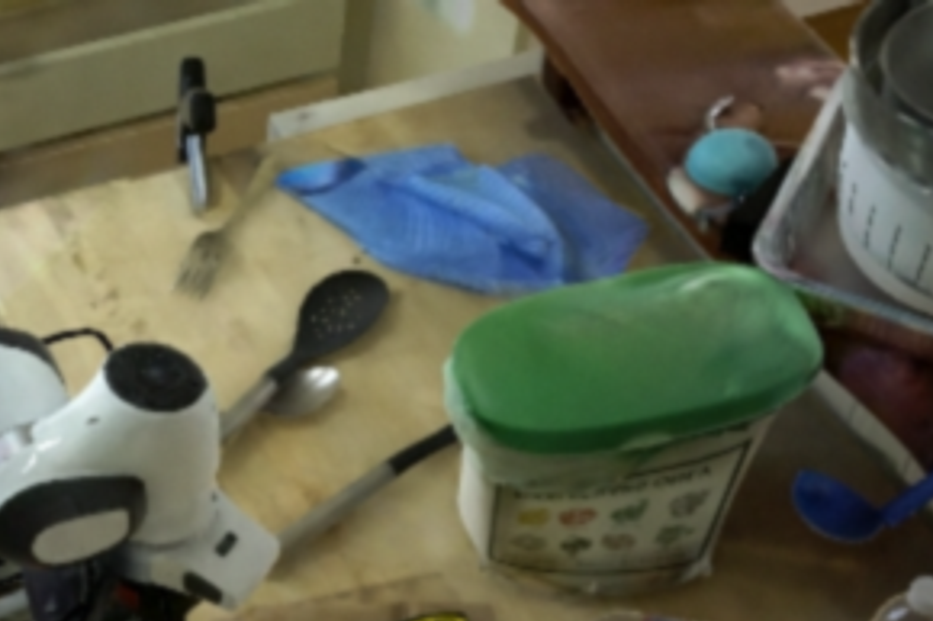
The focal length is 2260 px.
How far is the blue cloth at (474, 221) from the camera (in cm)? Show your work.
Real size ≈ 33.7 cm
Edge pixels: (302, 204), (642, 239)
Size in the image = √((642 - 302)² + (239 - 204)²) = 342 px
Depth = focal length × real size / size in the image = 2260 × 33.7 / 342 = 222.7 cm
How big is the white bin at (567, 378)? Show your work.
Real size ≈ 27.7 cm
Edge pixels: (619, 273), (661, 588)
Size in the image = √((661 - 619)² + (588 - 273)²) = 318 px
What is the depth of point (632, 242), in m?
2.231
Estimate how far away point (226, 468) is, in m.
2.016
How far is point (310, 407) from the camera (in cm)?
205.7
